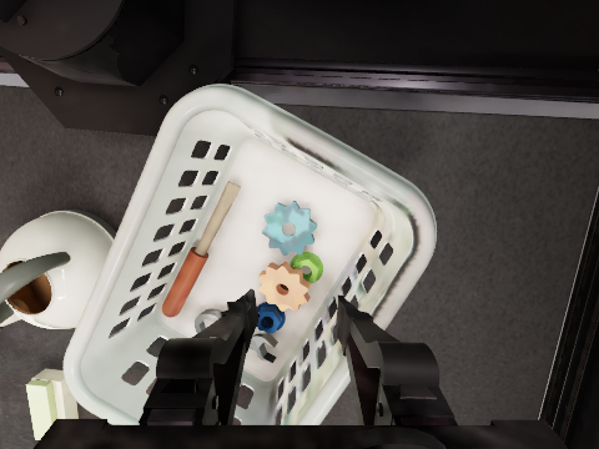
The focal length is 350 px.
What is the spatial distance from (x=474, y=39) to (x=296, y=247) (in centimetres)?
23.5

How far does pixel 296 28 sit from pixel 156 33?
124mm

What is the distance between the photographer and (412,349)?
0.12 meters

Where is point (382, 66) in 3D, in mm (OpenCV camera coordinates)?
(68, -130, 292)

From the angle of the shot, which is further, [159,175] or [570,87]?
[570,87]

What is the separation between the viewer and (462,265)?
13.21 inches

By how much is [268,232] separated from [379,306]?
5.46 inches

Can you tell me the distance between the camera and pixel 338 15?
30.7cm

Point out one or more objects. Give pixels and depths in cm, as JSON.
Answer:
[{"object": "green toy nut", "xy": [297, 262], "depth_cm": 33.4}, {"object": "toy screwdriver", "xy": [170, 309], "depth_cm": 35.4}]

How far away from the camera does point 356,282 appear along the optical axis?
29.7 cm

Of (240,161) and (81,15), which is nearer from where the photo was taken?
(81,15)

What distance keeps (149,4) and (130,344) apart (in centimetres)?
28.5

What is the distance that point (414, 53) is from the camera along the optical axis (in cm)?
30.6

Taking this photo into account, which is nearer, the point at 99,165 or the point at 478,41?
the point at 478,41

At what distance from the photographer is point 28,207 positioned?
0.38 metres

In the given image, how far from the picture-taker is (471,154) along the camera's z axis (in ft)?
1.03

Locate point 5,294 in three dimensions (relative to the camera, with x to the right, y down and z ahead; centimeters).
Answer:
(-22.9, 5.5, 27.0)

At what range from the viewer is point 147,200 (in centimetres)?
24.0
